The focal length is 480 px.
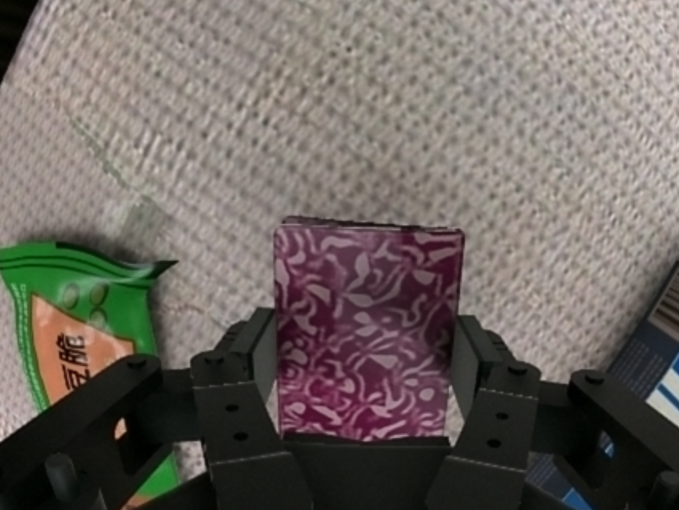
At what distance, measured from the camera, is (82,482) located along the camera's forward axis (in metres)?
0.072

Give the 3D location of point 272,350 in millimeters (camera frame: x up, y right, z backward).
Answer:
(-29, -20, -141)

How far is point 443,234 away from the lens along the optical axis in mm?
136

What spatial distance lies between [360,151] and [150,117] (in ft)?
0.363

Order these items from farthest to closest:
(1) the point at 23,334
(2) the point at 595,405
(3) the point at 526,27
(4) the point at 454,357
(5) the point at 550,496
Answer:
(1) the point at 23,334, (3) the point at 526,27, (4) the point at 454,357, (2) the point at 595,405, (5) the point at 550,496

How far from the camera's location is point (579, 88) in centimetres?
20.2

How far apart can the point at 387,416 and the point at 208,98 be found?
0.170 meters

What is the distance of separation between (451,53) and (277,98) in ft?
0.282

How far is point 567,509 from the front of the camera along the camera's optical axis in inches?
2.37

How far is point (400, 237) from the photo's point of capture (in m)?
0.136

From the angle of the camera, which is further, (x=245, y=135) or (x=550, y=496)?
(x=245, y=135)

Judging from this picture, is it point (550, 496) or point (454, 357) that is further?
point (454, 357)

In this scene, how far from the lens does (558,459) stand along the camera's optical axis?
101 mm

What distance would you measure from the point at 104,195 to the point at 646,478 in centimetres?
26.2

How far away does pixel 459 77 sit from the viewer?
8.19 inches

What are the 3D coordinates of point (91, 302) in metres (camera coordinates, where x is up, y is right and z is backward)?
(-0.026, -0.134, -0.233)

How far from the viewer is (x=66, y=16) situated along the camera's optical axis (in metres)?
0.219

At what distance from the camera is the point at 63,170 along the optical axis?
0.781 feet

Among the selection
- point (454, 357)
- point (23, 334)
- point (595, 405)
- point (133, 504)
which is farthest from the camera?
point (133, 504)

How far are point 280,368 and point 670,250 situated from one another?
0.211m

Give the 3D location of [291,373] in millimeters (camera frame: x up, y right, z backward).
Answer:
(-38, -16, -149)

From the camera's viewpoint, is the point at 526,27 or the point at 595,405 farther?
the point at 526,27

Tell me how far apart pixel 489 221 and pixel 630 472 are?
15.9 cm
